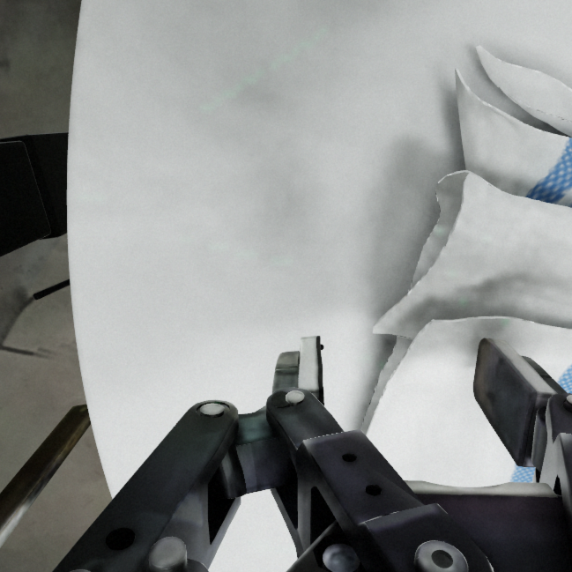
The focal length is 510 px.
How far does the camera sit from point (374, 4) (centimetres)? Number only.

16.8

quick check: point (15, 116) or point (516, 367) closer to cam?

point (516, 367)

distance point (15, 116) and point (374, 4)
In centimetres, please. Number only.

86.0

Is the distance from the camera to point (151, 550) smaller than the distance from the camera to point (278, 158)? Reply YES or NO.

YES.

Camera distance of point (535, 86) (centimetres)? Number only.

16.5

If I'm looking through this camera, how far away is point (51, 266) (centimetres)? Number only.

93.6

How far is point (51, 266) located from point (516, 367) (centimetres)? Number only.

93.8

